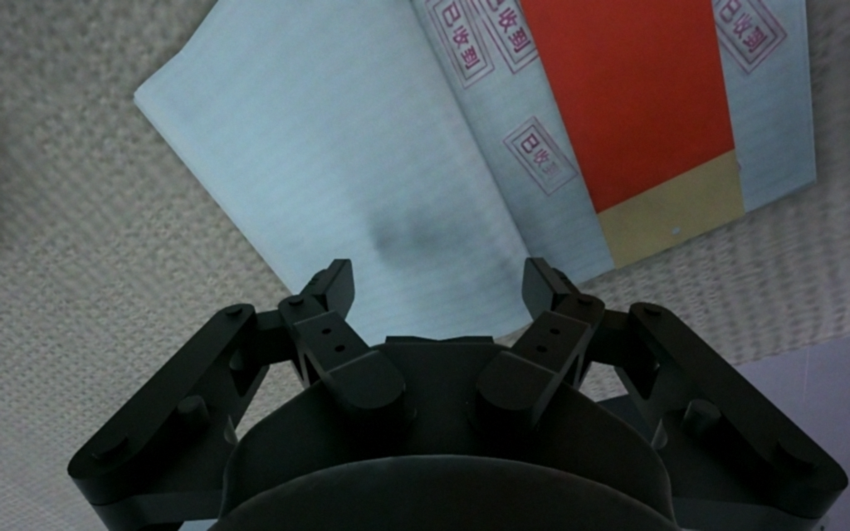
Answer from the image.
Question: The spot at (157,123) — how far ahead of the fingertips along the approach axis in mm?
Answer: Roughly 35 millimetres ahead of the tips.

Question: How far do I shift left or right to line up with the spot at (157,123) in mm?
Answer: 146 millimetres to the left, approximately.

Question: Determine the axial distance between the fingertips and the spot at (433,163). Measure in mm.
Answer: 14 millimetres or so.

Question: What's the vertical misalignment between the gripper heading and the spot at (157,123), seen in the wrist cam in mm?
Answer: That's 67 millimetres up, gripper frame.

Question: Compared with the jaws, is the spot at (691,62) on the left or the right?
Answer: For the spot at (691,62), it's right.

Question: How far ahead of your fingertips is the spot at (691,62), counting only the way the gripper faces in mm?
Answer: 29 millimetres forward.

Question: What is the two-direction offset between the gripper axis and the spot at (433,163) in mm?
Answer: Correction is 2 millimetres to the left and 50 millimetres up.

